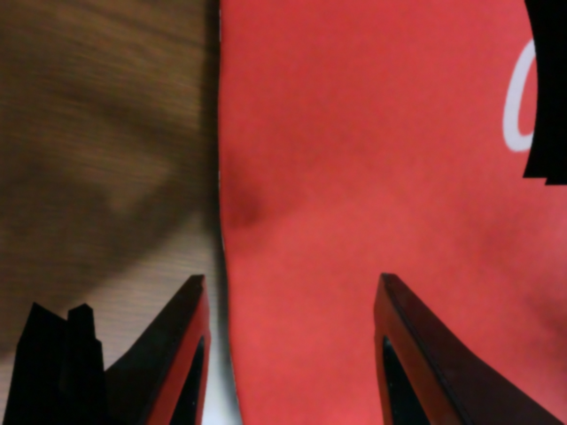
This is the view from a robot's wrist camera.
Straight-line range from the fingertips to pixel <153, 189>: 5.7 centimetres.
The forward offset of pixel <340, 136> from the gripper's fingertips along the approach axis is 5.2 centimetres.
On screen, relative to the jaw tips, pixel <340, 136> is higher.
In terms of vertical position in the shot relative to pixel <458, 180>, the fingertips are further down.
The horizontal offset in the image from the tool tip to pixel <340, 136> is 1.6 centimetres right.
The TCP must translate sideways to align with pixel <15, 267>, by 7.6 centimetres left.
